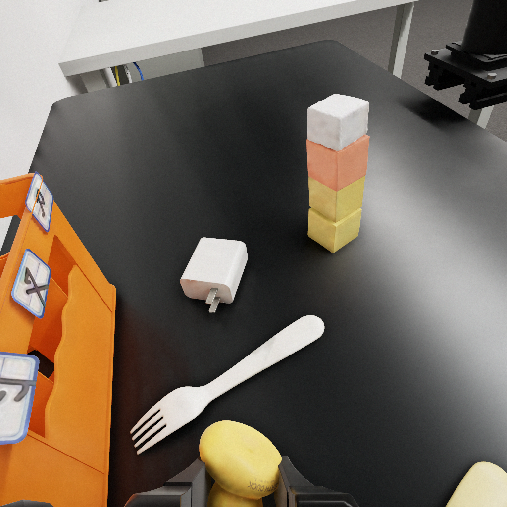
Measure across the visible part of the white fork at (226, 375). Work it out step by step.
Real span ≈ 15.6 cm
Opposite edges: (132, 437), (318, 317)
Apparent span = √((318 − 132)² + (437 − 317)²) = 221 px
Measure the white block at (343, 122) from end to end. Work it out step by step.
Real span ≈ 4.6 cm
Opposite edges: (307, 120), (367, 124)
Apparent span = √((367 − 307)² + (124 − 120)²) = 60 px
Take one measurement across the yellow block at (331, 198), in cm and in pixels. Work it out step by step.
Real span ≈ 4.7 cm
Opposite edges: (309, 199), (362, 198)
Apparent span = √((362 − 309)² + (199 − 198)²) = 53 px
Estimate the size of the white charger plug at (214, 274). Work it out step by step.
Real span ≈ 5.9 cm
Opposite edges: (202, 299), (231, 240)
Apparent span = √((231 − 202)² + (299 − 240)²) = 66 px
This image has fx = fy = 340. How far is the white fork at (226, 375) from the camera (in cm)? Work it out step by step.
Depth = focal length × real span / apparent span = 340 × 15.6 / 221 = 24.0 cm
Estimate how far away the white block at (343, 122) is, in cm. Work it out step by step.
Depth = focal length × real span / apparent span = 340 × 4.6 / 60 = 26.1 cm
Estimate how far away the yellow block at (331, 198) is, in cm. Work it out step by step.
Depth = focal length × real span / apparent span = 340 × 4.7 / 53 = 30.2 cm
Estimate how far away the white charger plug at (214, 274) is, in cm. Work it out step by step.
Depth = focal length × real span / apparent span = 340 × 5.9 / 66 = 30.4 cm
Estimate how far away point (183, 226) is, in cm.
37.8
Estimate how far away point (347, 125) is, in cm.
24.8
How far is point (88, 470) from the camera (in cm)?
19.6
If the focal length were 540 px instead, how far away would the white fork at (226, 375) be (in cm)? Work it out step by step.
Depth = focal length × real span / apparent span = 540 × 15.6 / 221 = 38.1 cm
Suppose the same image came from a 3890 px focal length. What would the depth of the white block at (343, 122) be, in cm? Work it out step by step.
Depth = focal length × real span / apparent span = 3890 × 4.6 / 60 = 298.2 cm
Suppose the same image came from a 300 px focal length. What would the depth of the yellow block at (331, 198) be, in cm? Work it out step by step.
Depth = focal length × real span / apparent span = 300 × 4.7 / 53 = 26.6 cm
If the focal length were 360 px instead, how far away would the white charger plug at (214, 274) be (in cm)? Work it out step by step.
Depth = focal length × real span / apparent span = 360 × 5.9 / 66 = 32.2 cm
